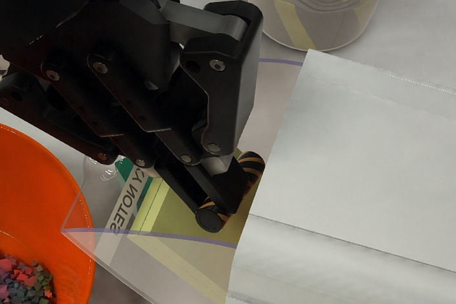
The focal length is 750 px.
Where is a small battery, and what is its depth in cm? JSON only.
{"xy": [206, 219], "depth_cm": 34.4}
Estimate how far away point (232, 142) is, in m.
0.290
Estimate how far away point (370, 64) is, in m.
0.520
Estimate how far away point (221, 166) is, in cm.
31.7
